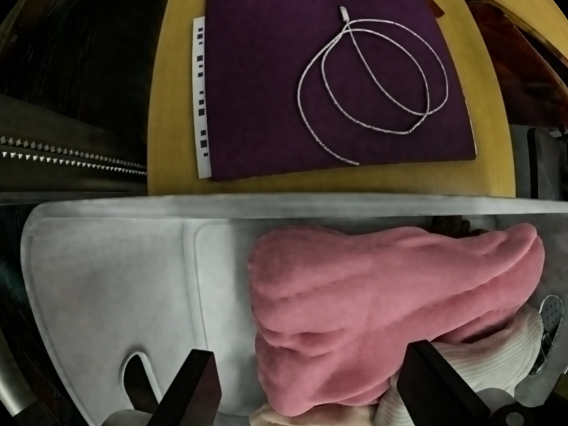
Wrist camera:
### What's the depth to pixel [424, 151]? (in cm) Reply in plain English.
The depth is 20.0 cm.

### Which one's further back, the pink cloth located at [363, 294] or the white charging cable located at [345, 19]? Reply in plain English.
The white charging cable lies farther out.

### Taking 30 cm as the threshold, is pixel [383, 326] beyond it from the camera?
no

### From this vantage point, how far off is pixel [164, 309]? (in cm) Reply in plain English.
Maybe 16.0 cm.

